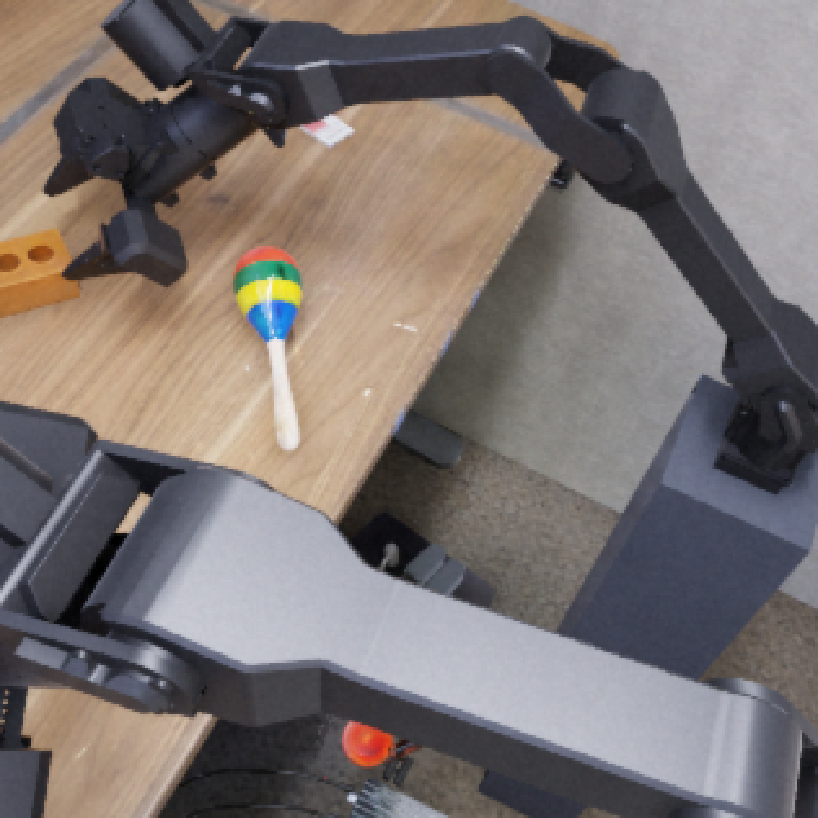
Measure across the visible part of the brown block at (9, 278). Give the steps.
Physical size ≈ 6.0 cm
Edge pixels: (0, 243), (18, 313)
Apparent size = sqrt((18 - 0)^2 + (313 - 243)^2) = 72 px
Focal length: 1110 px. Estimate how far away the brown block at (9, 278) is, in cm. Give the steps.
Depth = focal length * physical size / apparent size = 1110 * 6.0 / 72 = 92.5 cm
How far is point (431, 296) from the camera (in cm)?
104.5
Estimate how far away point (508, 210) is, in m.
1.135
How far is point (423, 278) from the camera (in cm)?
105.7
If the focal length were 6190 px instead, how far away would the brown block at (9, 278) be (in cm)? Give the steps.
Depth = focal length * physical size / apparent size = 6190 * 6.0 / 72 = 515.8 cm
